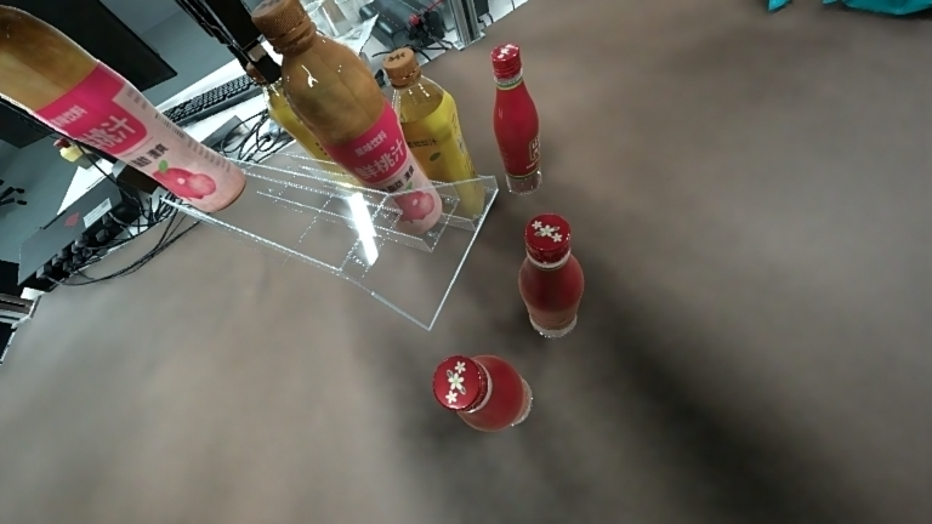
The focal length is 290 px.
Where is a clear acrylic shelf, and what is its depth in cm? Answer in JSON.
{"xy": [299, 191], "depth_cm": 31.7}
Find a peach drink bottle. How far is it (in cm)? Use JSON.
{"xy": [35, 60], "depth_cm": 20.7}
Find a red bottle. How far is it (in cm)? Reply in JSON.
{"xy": [557, 305], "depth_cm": 22.3}
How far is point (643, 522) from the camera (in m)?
0.24
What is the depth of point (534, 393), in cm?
30.4
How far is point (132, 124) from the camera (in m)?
0.26
